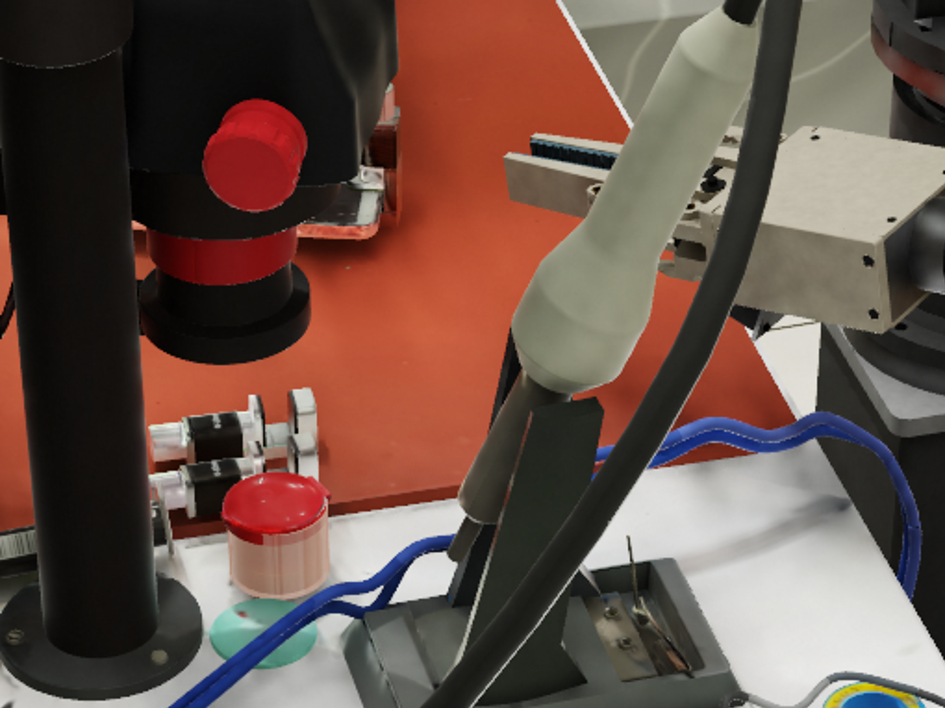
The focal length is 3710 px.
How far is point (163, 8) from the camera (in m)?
1.298
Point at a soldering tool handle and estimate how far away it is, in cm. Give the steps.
Position in the image: (688, 119)
Edge pixels: (544, 257), (650, 314)
Apparent size = √((650 − 544)² + (314 − 257)²) = 120 px
Physical size ≈ 4.3 cm
Depth = focal length × physical size ÷ apparent size = 3710 × 4.3 ÷ 120 = 132.9 cm
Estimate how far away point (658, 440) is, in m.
1.119
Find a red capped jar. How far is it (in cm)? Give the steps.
Position in the image: (286, 553)
Edge pixels: (230, 572), (329, 546)
Apparent size = √((329 − 230)² + (572 − 546)²) = 102 px
Physical size ≈ 4.1 cm
Depth = focal length × physical size ÷ apparent size = 3710 × 4.1 ÷ 102 = 149.1 cm
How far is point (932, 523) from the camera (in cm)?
173.2
